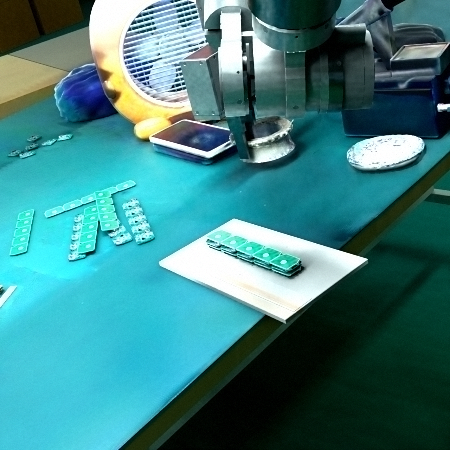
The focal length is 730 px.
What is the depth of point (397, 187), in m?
0.932
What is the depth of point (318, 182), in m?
0.998
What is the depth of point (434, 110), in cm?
101.5
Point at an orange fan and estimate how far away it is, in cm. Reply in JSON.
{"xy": [124, 90], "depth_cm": 126.6}
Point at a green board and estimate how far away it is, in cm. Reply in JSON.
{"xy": [138, 228], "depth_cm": 99.0}
